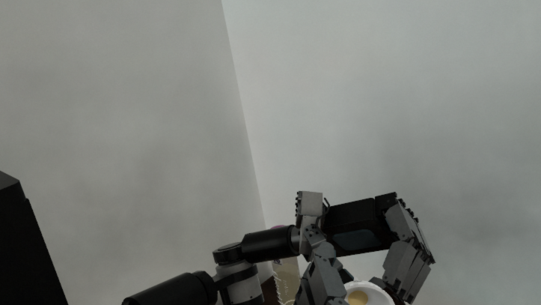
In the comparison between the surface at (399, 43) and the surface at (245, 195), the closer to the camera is the surface at (399, 43).
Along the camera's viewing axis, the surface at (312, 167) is 1120 millimetres out.
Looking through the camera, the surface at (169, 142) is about 1072 millimetres away.
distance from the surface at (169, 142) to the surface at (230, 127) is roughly 170 millimetres
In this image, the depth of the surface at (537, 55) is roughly 722 millimetres.
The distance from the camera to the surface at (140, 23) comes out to 987 millimetres.
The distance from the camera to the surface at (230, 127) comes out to 1190 millimetres.
